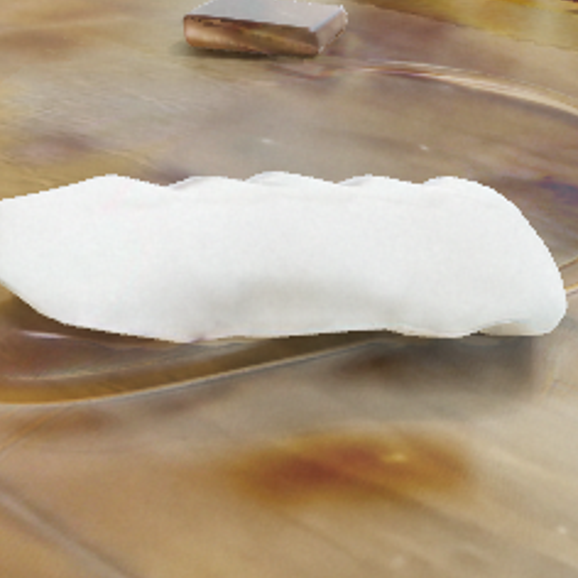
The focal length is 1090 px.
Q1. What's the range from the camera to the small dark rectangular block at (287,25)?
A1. Approximately 706 millimetres.

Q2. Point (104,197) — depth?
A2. Estimated at 418 millimetres.

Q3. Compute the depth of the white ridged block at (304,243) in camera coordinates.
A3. That's 374 millimetres.

